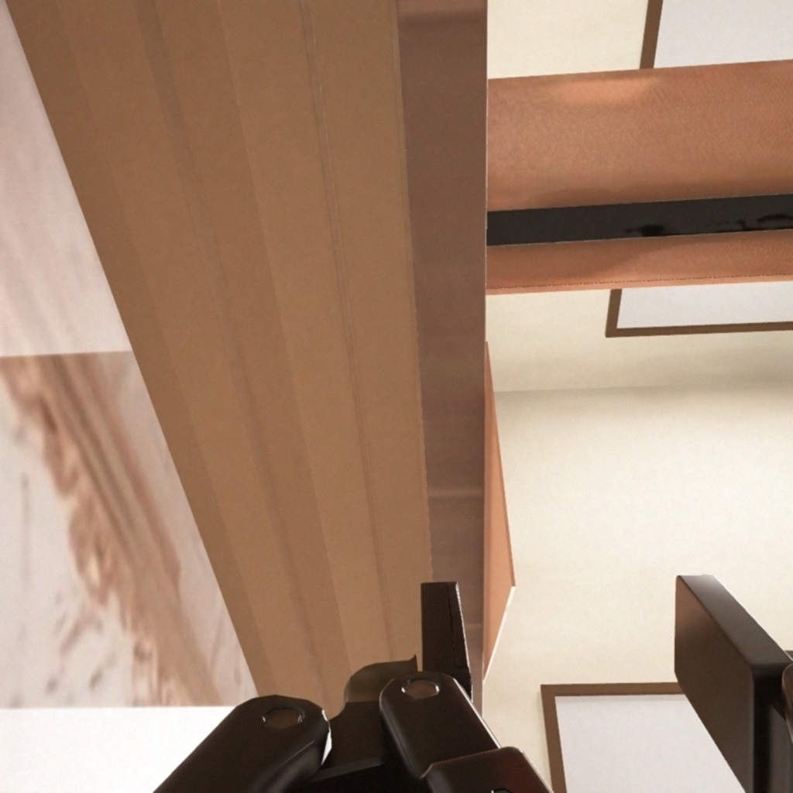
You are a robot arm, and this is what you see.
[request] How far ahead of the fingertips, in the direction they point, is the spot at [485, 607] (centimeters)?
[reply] The along-axis distance from the fingertips to the spot at [485, 607] works out to 16 cm.
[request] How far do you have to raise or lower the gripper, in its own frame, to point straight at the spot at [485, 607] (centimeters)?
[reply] The gripper's vertical error to the spot at [485, 607], expressed in its own frame, is 7 cm down.
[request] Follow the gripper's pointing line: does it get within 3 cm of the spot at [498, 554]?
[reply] Yes.
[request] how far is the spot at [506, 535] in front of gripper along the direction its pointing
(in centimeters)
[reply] The forward offset of the spot at [506, 535] from the gripper's fingertips along the approach axis is 3 cm.
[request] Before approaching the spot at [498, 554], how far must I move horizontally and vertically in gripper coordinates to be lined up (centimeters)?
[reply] Aligning the claw with the spot at [498, 554] in the end effector's frame takes 1 cm left and 1 cm down.
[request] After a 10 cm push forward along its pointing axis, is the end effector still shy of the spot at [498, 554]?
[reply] No.
